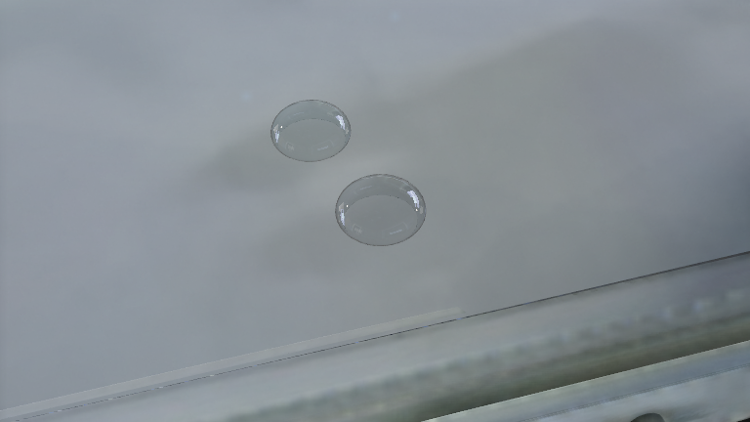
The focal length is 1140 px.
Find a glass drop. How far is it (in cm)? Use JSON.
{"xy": [362, 211], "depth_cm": 22.7}
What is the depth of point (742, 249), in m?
0.227
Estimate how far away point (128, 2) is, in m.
0.298
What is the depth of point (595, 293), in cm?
21.9
